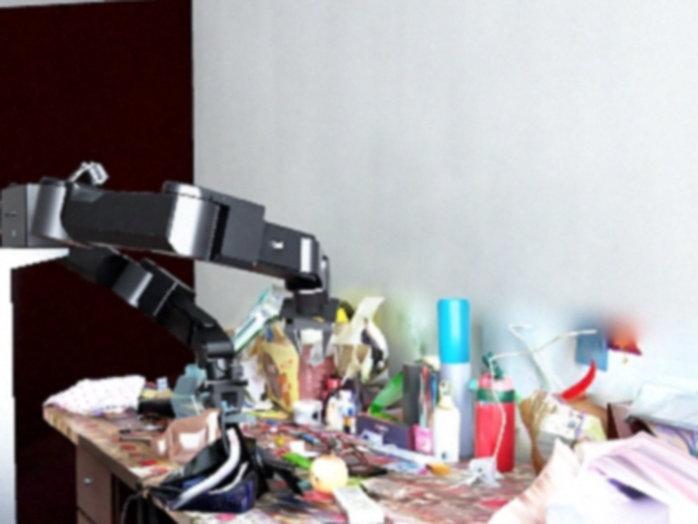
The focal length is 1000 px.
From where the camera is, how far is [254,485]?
1.60 m

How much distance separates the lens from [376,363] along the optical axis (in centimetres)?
225.4

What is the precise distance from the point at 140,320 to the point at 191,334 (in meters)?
1.38

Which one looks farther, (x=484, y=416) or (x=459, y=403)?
(x=459, y=403)

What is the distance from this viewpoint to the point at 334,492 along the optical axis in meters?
1.65

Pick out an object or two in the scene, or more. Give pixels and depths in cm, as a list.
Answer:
- white polka dot cloth [95, 403]: 238.4 cm
- black shoulder bag [242, 454]: 170.4 cm

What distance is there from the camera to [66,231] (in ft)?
5.57

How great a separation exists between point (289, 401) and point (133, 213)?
97.8 cm

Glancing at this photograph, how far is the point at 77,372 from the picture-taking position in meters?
3.57

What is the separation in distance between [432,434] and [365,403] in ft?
0.94

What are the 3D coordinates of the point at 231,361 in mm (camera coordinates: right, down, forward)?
(-252, 214, 2128)

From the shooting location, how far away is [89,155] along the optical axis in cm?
354.0

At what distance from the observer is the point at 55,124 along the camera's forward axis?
11.659ft

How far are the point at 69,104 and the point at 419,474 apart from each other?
89.13 inches

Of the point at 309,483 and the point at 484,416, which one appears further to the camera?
the point at 484,416

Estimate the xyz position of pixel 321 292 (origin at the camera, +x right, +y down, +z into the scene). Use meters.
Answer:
(-0.047, 0.053, 1.730)

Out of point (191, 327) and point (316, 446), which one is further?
point (191, 327)

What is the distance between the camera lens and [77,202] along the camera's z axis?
1.65 meters
